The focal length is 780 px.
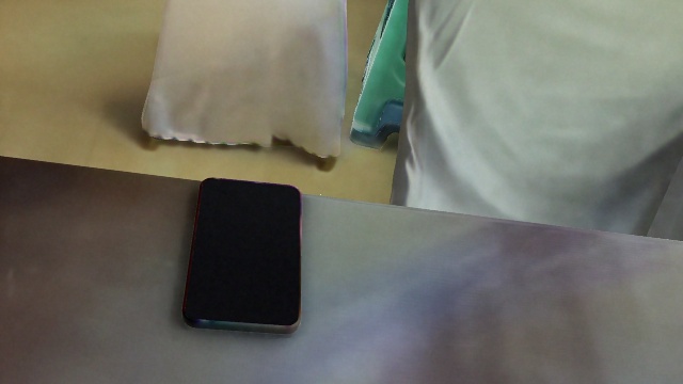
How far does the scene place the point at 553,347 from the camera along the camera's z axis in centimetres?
63.4

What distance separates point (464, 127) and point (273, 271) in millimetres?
509

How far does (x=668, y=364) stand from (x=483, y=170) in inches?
19.52

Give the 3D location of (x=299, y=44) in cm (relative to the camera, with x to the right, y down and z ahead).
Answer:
(-8.9, -31.3, 166.1)

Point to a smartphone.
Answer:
(231, 248)

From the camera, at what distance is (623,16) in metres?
0.99

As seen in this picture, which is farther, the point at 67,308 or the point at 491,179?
the point at 491,179

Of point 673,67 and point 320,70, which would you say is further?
point 320,70

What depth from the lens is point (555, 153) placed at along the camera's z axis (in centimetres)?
108.7

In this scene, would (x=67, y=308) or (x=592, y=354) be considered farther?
(x=592, y=354)

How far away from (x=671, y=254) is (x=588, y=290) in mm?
111

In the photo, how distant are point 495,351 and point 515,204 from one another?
53.7cm

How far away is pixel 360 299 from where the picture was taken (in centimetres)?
63.7

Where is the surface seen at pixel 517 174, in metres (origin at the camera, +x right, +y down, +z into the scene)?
(0.248, -0.025, 1.106)

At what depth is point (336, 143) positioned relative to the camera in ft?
6.12

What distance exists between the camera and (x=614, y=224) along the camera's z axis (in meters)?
1.15

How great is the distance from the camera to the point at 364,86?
1896 mm

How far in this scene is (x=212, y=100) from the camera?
1.77m
